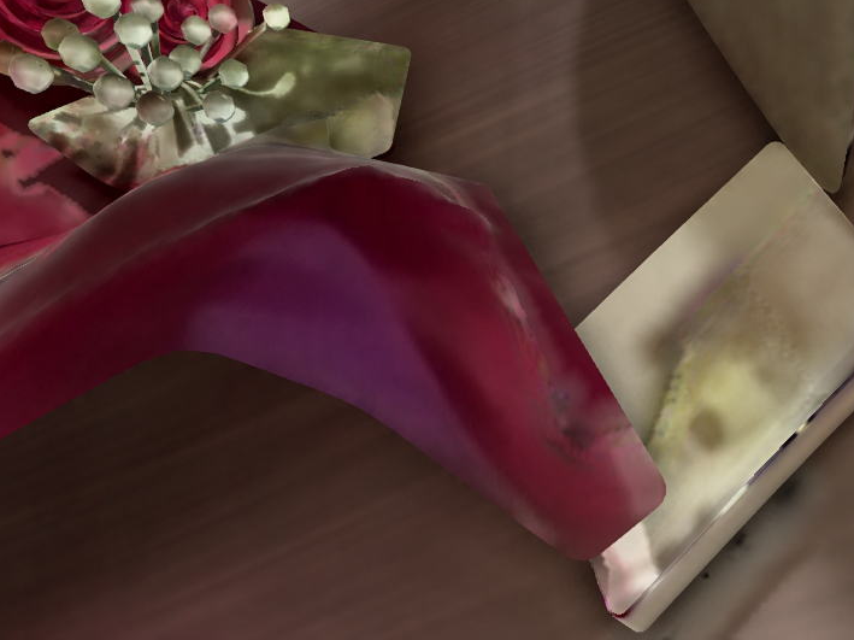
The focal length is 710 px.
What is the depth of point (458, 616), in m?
0.13
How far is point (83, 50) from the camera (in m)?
0.14
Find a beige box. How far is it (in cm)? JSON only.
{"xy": [759, 370], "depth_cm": 12.1}
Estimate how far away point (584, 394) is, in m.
0.12
